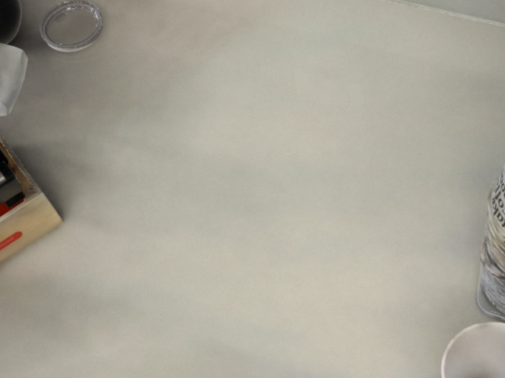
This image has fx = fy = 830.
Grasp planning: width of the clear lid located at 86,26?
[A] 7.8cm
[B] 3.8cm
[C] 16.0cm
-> A
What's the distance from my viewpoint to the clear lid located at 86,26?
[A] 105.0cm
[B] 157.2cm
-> A
